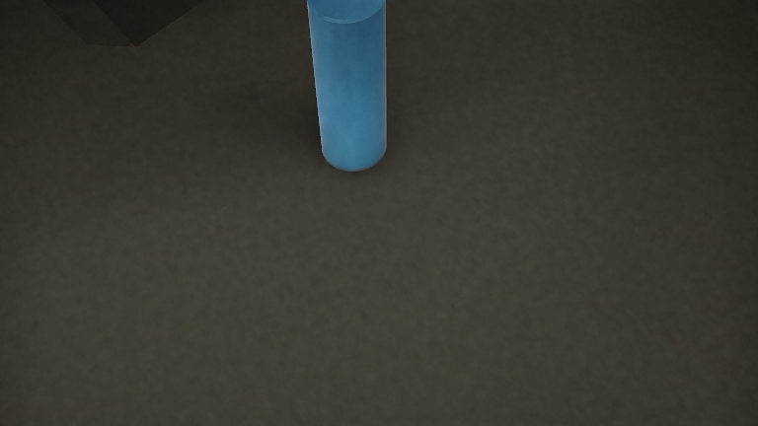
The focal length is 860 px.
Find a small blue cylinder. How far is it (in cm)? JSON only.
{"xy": [344, 84], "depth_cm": 18.4}
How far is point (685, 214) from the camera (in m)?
0.203
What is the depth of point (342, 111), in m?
0.191
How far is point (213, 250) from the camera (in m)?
0.198
